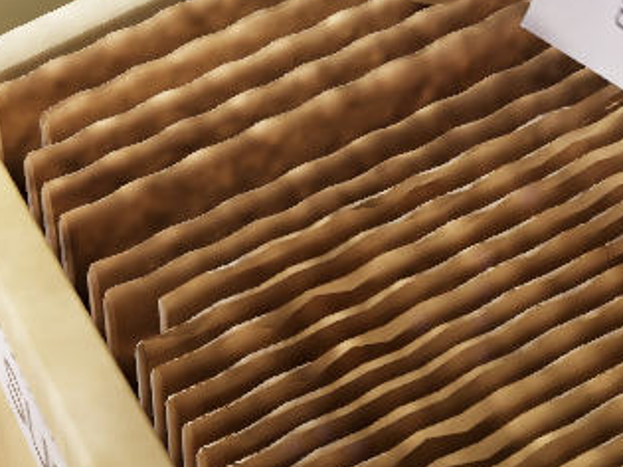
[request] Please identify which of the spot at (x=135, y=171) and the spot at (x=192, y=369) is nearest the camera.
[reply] The spot at (x=192, y=369).
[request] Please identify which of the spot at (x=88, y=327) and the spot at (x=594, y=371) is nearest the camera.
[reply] The spot at (x=594, y=371).
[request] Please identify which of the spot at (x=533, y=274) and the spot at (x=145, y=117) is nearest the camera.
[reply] The spot at (x=533, y=274).
